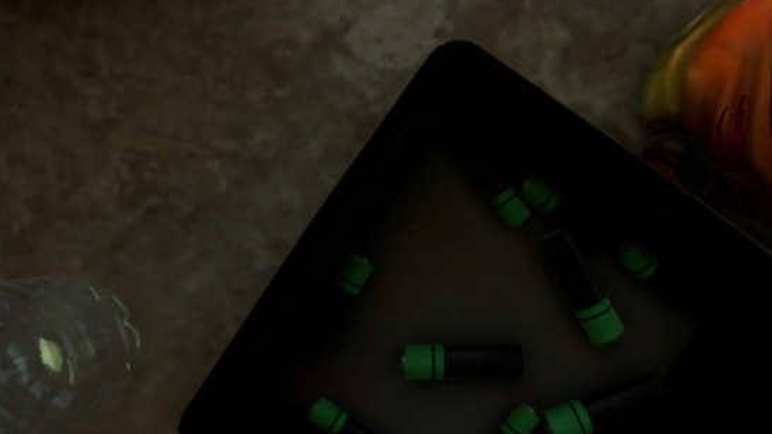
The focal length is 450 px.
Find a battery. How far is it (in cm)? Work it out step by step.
Location: (495, 360)
Endpoints: (402, 362), (524, 360)
Size in the image = sqrt((524 - 402)**2 + (362 - 360)**2) = 122 px
Physical size ~ 5.0 cm
Depth = focal length * physical size / size in the image = 450 * 5.0 / 122 = 18.4 cm
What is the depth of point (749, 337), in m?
0.17
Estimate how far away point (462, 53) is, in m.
0.15
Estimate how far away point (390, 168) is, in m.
0.17
